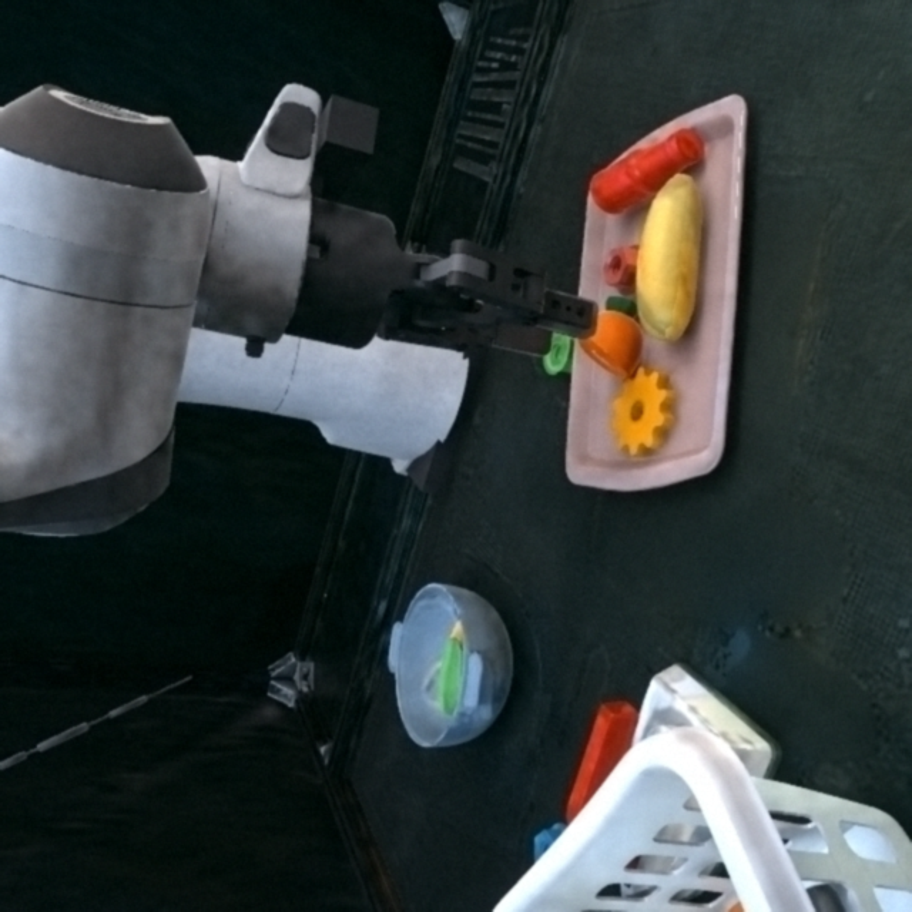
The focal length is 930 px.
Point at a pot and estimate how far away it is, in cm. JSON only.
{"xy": [413, 646], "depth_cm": 72.6}
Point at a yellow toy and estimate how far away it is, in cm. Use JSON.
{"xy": [674, 217], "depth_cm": 52.0}
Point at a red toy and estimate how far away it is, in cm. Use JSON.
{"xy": [634, 171], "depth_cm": 56.1}
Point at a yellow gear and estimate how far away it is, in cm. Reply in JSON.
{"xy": [644, 426], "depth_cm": 54.5}
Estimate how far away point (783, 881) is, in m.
0.28
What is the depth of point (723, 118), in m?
0.52
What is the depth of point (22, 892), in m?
0.70
